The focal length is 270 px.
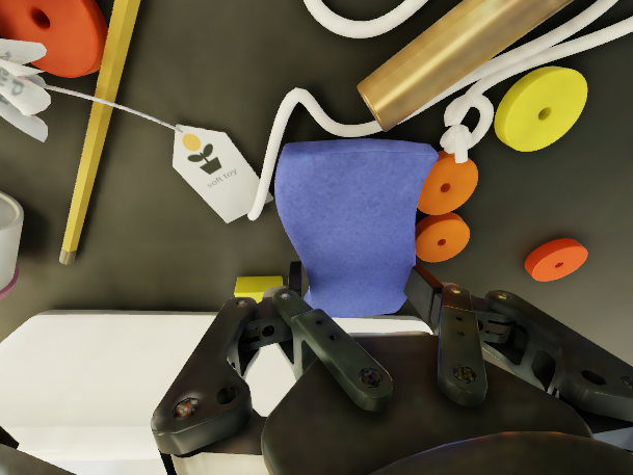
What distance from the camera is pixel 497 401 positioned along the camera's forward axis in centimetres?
7.3

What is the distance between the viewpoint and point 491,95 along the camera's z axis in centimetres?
12.7

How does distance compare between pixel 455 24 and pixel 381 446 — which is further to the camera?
pixel 455 24

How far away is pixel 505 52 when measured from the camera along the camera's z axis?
0.117 meters

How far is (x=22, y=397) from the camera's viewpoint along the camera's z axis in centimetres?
14.7

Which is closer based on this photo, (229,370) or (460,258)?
(229,370)

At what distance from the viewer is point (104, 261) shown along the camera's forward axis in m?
0.178

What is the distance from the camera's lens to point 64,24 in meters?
0.095

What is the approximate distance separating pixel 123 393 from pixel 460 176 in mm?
227

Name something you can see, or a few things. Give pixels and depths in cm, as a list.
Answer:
- pencil (78,205): 14.2 cm
- yellow disc (526,119): 12.4 cm
- gold cylinder (477,31): 9.3 cm
- white cord (503,62): 11.4 cm

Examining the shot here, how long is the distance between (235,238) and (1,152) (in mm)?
118

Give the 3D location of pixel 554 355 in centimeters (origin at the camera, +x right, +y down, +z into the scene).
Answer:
(8.3, 4.2, 9.3)

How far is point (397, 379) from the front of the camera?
79mm

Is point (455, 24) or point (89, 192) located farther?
point (89, 192)

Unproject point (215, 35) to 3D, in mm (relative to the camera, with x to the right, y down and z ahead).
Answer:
(-40, -80, 107)

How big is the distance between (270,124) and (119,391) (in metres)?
0.175

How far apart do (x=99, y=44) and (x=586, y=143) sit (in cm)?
23.1

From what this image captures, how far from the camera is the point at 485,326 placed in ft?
0.391
